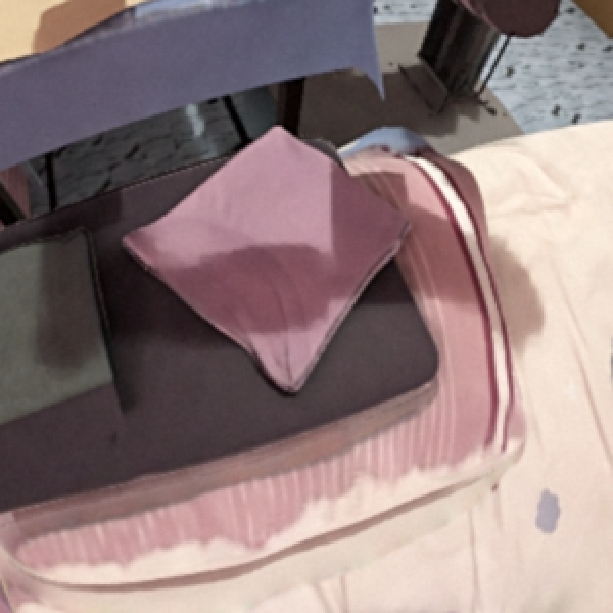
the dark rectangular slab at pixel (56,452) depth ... 0.35 m
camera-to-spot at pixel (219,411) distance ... 0.39 m
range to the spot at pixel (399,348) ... 0.44 m
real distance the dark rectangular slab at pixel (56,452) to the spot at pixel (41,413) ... 0.04 m
